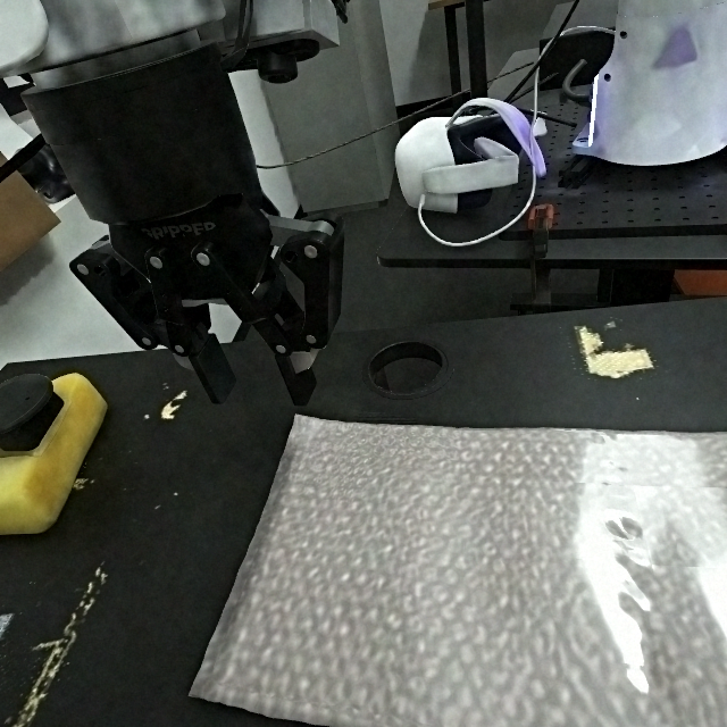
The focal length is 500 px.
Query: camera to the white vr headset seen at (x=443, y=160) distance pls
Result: About 62.2 cm.
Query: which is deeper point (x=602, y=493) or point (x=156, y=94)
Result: Point (x=602, y=493).
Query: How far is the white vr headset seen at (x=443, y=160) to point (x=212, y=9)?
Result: About 48.9 cm.
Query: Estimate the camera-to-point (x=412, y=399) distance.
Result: About 44.3 cm.
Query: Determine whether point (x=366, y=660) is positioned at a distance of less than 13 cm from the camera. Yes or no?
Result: No.
